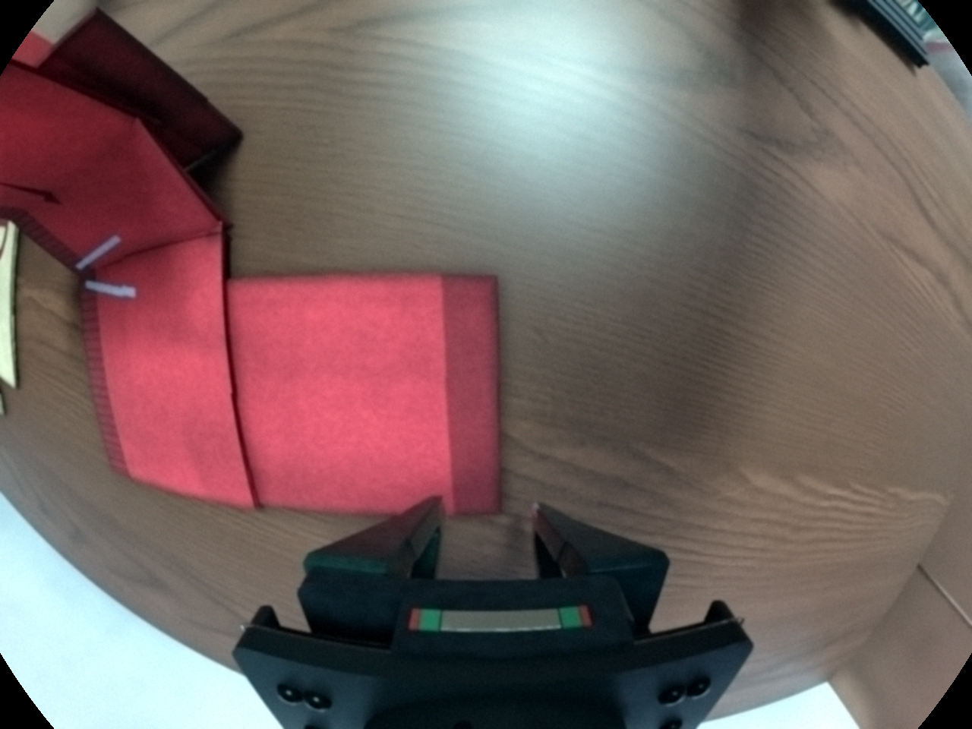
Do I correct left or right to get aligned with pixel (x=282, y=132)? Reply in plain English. Left, I think.
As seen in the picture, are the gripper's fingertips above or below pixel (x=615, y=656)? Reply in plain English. In the picture, the gripper's fingertips are above pixel (x=615, y=656).
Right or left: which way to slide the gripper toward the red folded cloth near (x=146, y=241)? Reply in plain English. Left, no doubt.
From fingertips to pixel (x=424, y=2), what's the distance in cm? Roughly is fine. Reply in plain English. 26 cm away.
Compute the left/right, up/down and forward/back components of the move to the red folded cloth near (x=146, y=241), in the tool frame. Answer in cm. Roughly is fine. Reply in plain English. Shift 19 cm left, 13 cm up and 2 cm forward.
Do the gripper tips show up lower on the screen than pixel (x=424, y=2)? Yes.
